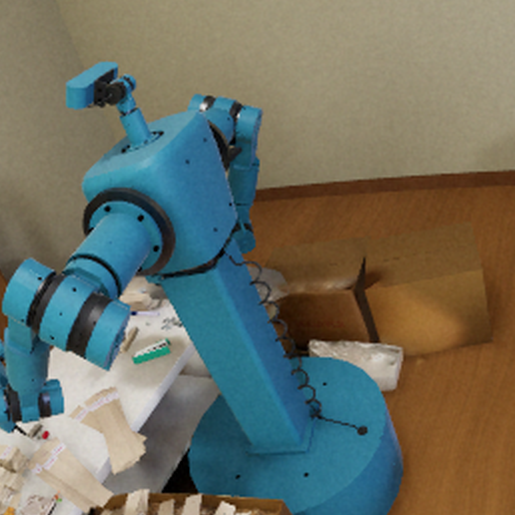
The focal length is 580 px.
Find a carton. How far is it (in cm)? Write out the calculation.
Position in the image: (418, 298)
Opposite edges: (414, 231), (435, 351)
Apparent size = sqrt((435 - 414)^2 + (351 - 231)^2) = 122 px
Physical size ≈ 42.4 cm
Distance from the camera = focal length * physical size / apparent size = 580 * 42.4 / 122 = 201.6 cm
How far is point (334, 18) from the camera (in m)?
2.51
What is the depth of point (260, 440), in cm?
142.4
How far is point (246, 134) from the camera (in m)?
1.36
